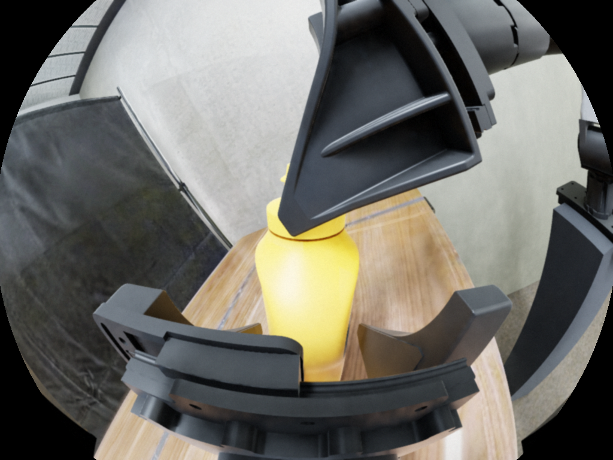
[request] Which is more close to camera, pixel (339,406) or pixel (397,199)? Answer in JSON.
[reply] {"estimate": "pixel (339,406)"}
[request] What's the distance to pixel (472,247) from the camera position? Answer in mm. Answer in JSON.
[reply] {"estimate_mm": 717}
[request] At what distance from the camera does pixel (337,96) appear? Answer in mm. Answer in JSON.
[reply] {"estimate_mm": 64}
